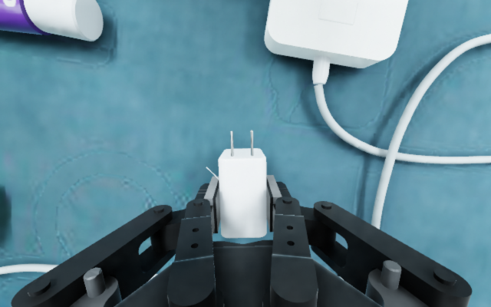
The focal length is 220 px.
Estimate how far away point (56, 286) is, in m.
0.065
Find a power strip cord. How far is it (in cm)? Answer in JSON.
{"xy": [334, 128], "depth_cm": 17.6}
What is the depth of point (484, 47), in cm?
18.1
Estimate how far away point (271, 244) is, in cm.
8.4
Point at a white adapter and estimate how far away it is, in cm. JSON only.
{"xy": [248, 221], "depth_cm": 13.4}
